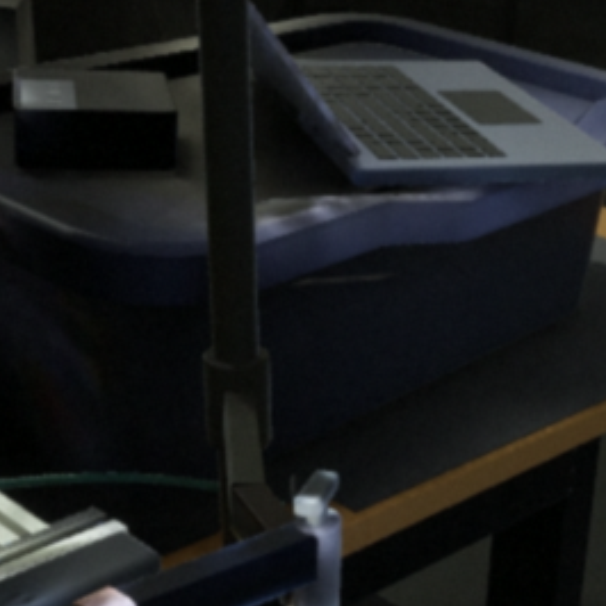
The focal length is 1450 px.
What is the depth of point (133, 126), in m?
1.05
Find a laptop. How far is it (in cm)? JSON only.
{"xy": [493, 142], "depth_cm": 115.7}
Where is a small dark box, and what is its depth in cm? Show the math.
Location: (112, 108)
Opposite edges: (13, 119), (177, 119)
Size in the image = 177 - 13 = 164 px
Real size ≈ 11.6 cm
Distance from the camera = focal length × real size / size in the image = 1450 × 11.6 / 164 = 102.6 cm
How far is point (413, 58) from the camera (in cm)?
144.2
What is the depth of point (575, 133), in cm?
119.9
